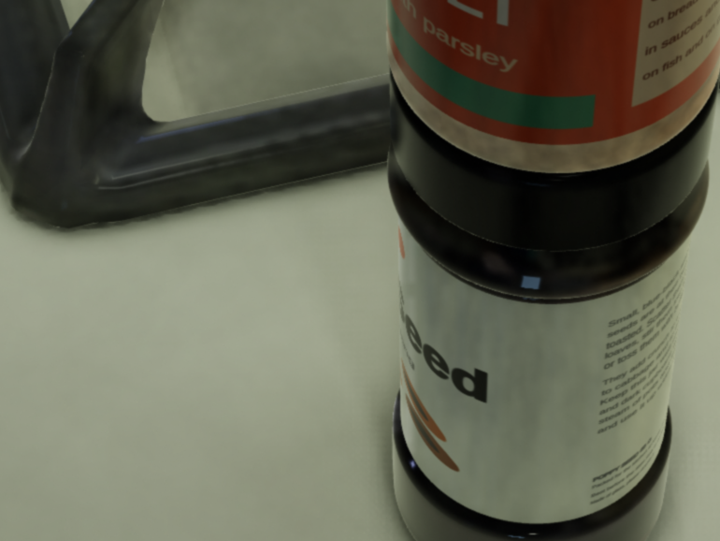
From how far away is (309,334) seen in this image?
0.444 m

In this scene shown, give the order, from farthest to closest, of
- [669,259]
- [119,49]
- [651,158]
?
[119,49], [669,259], [651,158]

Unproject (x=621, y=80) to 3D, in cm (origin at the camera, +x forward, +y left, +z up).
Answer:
(31.2, -3.2, 2.3)

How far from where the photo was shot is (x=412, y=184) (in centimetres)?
34.4

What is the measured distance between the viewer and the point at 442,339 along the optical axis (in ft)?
1.201

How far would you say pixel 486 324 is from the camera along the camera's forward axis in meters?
0.356

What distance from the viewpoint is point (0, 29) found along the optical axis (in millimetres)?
480

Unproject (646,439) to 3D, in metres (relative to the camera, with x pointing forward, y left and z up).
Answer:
(0.390, -0.044, -0.026)

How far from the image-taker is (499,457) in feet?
1.251

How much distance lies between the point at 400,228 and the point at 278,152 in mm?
100

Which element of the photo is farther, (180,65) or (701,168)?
(180,65)

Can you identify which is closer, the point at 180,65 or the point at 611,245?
the point at 611,245

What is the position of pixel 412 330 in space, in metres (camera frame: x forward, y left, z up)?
(0.375, -0.008, -0.009)

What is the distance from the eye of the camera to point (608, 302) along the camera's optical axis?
0.351m

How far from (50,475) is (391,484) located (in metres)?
0.058

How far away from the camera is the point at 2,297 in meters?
0.451

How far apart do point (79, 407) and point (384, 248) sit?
63mm

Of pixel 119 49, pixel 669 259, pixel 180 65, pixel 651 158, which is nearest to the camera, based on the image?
pixel 651 158

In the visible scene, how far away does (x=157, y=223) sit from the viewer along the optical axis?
46.0 cm

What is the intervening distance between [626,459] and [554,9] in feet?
0.354

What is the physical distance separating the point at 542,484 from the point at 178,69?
0.165m

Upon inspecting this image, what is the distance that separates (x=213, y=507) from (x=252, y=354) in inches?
1.26

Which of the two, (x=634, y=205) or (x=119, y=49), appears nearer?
(x=634, y=205)
